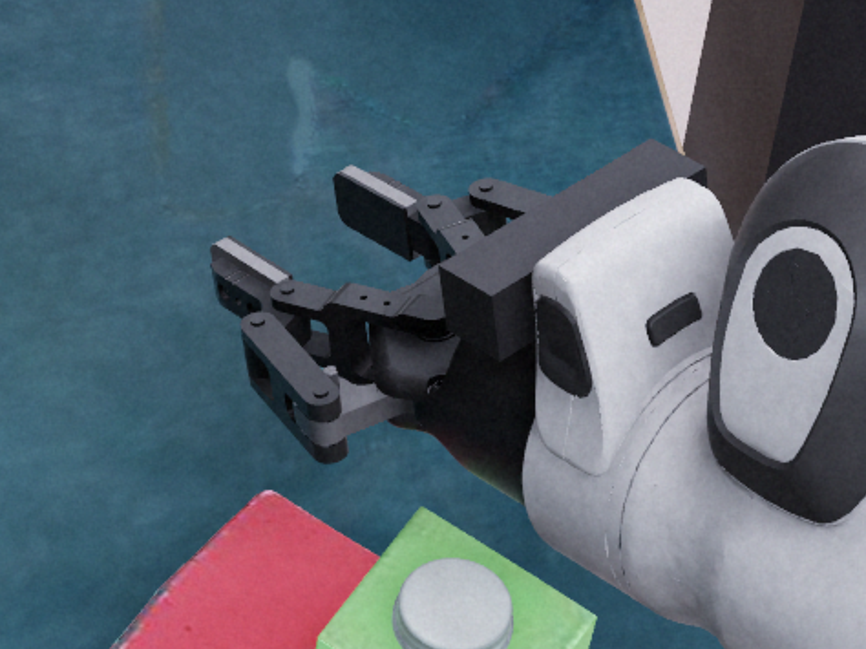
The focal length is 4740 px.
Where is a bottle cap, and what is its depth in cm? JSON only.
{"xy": [463, 624], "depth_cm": 158.7}
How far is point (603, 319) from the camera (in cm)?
144.3
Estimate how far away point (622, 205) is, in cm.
146.1
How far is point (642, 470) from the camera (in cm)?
144.7
